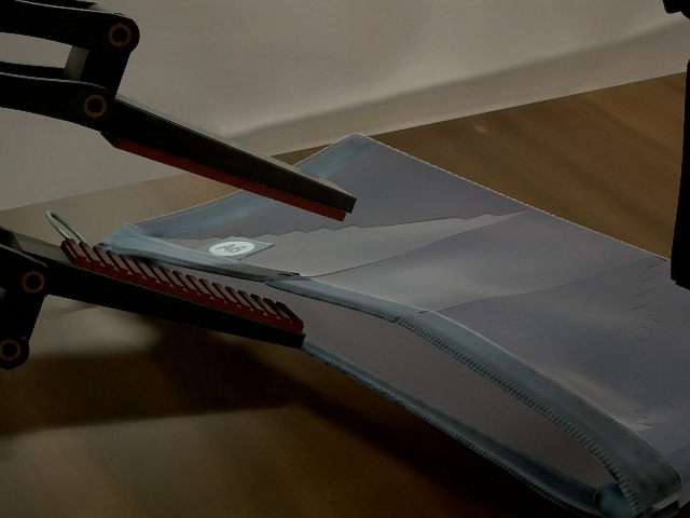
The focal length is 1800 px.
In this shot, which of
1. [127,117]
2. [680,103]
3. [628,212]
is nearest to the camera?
[127,117]

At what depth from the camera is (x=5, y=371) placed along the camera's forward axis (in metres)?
0.549

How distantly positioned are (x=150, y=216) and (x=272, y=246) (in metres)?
0.096

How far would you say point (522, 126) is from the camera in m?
0.707

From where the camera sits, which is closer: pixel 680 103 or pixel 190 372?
pixel 190 372

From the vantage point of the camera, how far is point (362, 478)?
49.2 cm

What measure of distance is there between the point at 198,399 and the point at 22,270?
0.079 meters

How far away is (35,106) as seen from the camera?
468mm

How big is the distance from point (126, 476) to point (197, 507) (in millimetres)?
26

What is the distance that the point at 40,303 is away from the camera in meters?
0.485

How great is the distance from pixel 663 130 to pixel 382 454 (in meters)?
0.250

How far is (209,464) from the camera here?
50.0 centimetres

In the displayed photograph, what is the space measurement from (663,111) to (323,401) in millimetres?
251

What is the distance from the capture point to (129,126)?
1.580ft

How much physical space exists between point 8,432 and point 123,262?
0.061m

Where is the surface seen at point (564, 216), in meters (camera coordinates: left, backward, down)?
(-0.077, -0.634, -0.015)

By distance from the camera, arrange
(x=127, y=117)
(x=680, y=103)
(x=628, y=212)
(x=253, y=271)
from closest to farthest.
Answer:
(x=127, y=117), (x=253, y=271), (x=628, y=212), (x=680, y=103)

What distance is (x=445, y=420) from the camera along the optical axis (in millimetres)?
490

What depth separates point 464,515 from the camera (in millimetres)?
475

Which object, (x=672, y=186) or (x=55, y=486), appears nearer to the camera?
(x=55, y=486)

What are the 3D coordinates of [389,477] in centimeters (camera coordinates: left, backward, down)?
(-1.2, -49.2, 6.0)

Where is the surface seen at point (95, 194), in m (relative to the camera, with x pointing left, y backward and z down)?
(0.092, -0.662, -0.024)

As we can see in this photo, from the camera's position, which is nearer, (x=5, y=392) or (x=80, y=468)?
(x=80, y=468)
